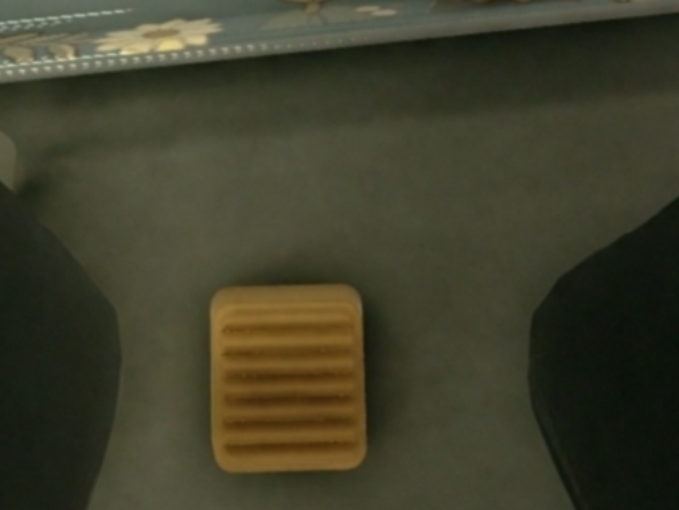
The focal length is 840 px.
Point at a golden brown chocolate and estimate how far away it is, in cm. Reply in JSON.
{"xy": [258, 373], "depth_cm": 11.3}
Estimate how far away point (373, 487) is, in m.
0.127
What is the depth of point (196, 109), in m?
0.134
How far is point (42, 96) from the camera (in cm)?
13.3
